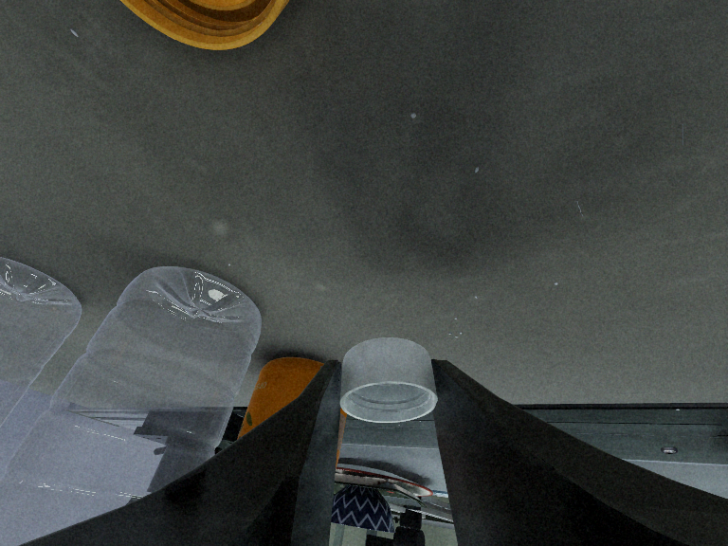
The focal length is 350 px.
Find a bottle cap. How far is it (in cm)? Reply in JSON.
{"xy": [386, 391], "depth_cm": 12.6}
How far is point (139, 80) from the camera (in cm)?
9.3
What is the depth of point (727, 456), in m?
0.24
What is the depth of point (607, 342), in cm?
15.9
